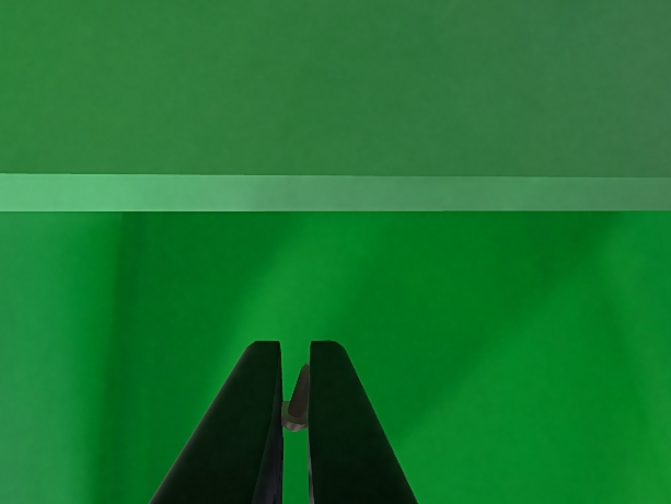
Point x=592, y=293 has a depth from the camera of 30 cm.
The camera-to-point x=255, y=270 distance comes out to 28 cm.
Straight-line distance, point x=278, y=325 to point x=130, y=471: 6 cm.
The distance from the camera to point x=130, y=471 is 24 cm.
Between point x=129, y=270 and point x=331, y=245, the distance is 7 cm.
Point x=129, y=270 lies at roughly 27 cm from the camera.
